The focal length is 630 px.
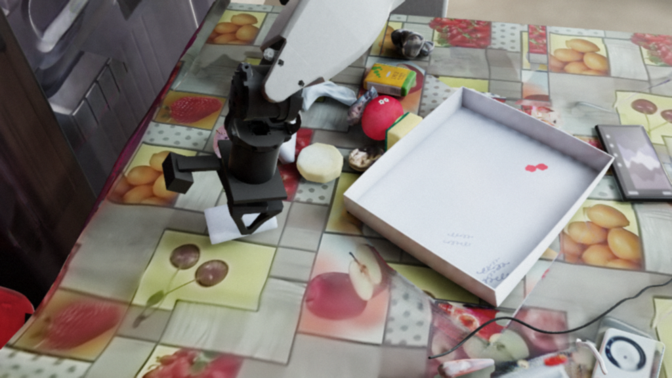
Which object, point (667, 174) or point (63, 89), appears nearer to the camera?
point (667, 174)

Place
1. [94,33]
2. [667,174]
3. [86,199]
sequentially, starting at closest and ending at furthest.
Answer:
[667,174] < [86,199] < [94,33]

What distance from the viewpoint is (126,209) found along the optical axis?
2.930 feet

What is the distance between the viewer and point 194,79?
109.5 centimetres

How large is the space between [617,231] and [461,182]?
0.711 ft

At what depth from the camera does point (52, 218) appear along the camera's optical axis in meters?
1.042

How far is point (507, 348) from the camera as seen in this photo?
0.734 meters

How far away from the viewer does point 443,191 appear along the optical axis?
35.50 inches

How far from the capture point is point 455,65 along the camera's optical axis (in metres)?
1.111

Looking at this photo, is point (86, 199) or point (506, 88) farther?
point (86, 199)

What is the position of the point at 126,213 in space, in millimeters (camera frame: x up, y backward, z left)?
(-35, -888, 295)

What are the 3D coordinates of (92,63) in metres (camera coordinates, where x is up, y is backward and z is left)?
(0.268, -1.348, 0.522)

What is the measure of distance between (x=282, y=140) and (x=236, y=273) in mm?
204

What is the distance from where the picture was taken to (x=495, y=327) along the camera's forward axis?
0.754 meters

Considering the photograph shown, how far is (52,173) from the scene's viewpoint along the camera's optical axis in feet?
3.388

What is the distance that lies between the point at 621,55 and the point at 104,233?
911 millimetres

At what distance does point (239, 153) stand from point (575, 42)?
728mm
